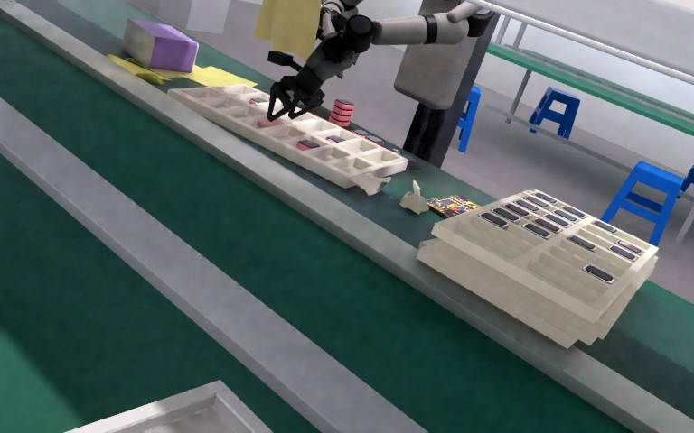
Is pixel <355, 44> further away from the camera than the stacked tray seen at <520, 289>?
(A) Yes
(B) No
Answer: A
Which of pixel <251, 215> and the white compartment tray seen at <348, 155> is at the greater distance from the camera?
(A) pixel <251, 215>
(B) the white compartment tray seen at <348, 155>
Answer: B
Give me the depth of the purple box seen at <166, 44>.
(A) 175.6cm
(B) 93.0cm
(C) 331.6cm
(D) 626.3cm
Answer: A
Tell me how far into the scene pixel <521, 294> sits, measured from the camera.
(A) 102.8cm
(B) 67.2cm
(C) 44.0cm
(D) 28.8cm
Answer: A
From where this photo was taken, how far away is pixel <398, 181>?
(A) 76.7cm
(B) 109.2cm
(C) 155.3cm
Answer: C
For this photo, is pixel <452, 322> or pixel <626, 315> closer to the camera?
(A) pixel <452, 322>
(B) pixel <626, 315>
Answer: A
